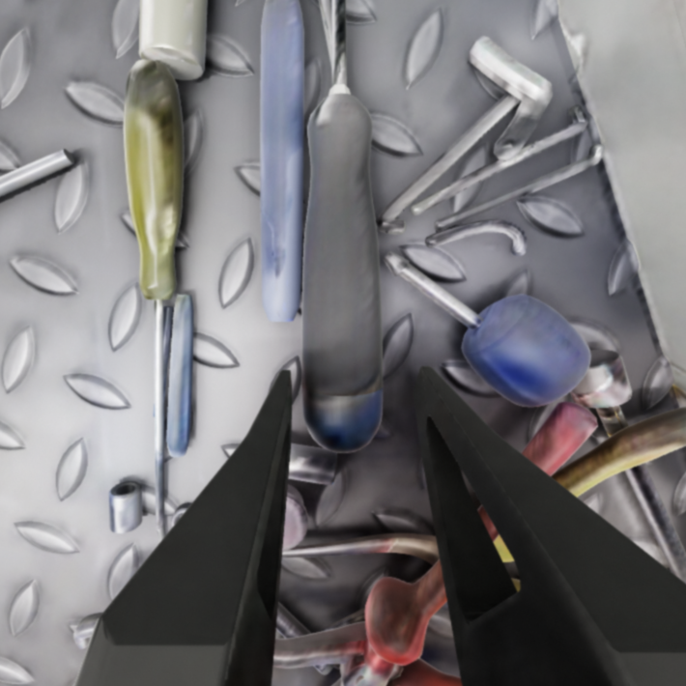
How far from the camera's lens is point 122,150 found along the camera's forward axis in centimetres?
12.3

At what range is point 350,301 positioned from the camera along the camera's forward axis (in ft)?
0.372

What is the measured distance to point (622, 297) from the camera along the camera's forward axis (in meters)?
0.148

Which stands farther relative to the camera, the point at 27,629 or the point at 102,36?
the point at 27,629

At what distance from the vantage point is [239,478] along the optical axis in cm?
7.4

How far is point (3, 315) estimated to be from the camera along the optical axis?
0.426ft

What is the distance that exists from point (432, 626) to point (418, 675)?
19 mm

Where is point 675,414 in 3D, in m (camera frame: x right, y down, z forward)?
(0.114, 0.024, 0.139)

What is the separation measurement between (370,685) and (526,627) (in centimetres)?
10.8

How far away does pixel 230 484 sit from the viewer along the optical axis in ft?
0.238

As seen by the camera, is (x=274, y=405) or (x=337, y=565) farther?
(x=337, y=565)

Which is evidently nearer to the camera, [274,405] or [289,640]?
[274,405]

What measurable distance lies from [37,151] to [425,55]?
144mm

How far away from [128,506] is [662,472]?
21.2cm

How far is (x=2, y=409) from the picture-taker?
136 millimetres

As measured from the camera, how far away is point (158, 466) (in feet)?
0.461

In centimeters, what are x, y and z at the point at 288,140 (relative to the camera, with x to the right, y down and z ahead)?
(-1.9, -6.7, 11.4)
